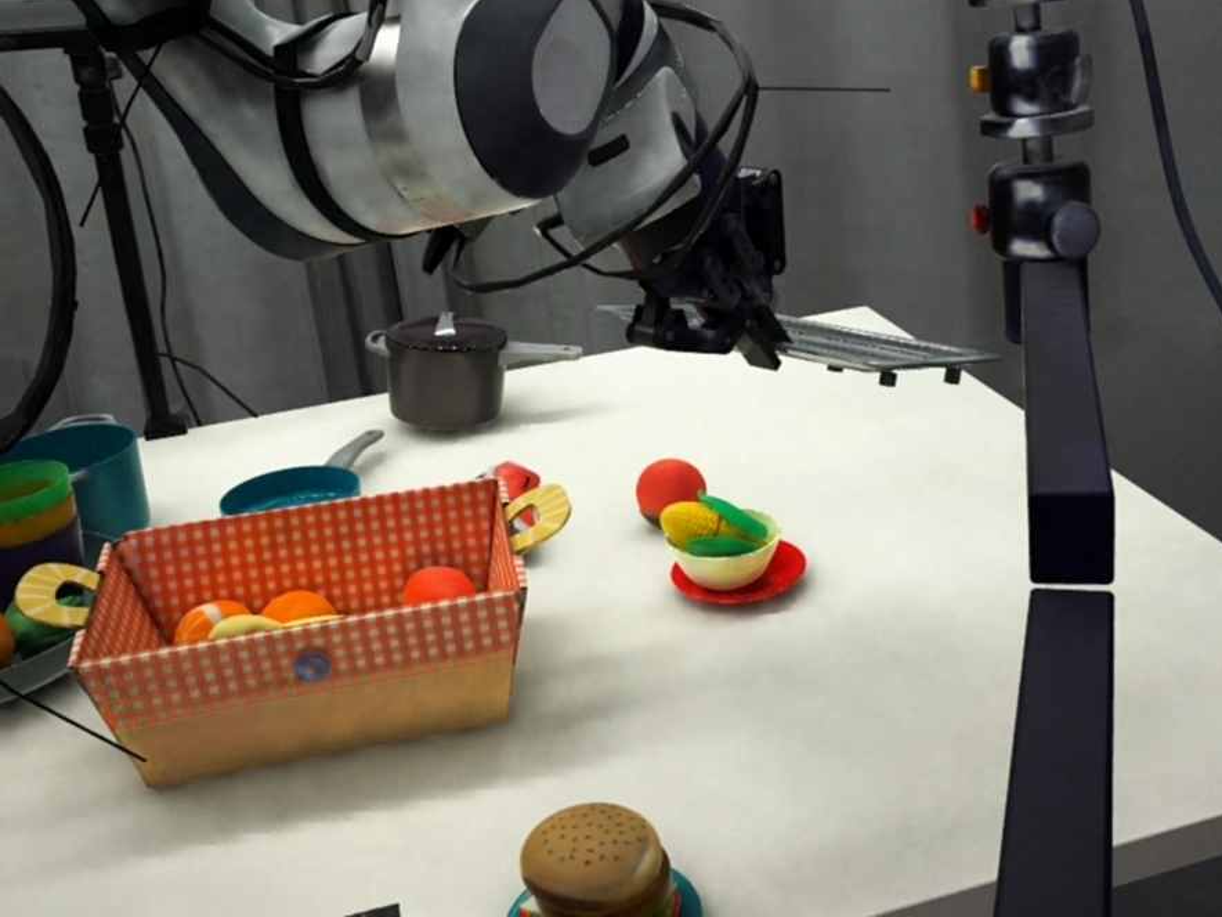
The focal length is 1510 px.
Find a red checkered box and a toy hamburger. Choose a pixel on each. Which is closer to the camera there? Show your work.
Red checkered box: pixel (447, 683), depth ≈ 91.4 cm
Toy hamburger: pixel (613, 844), depth ≈ 71.4 cm
Compare the depths: 71.4 < 91.4
Closer to the camera: toy hamburger
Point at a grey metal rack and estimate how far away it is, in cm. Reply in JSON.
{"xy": [841, 360], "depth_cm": 83.0}
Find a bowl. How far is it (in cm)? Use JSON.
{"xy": [711, 569], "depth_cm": 104.4}
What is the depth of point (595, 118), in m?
0.632
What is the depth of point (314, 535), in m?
1.035
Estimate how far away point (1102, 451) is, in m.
0.413
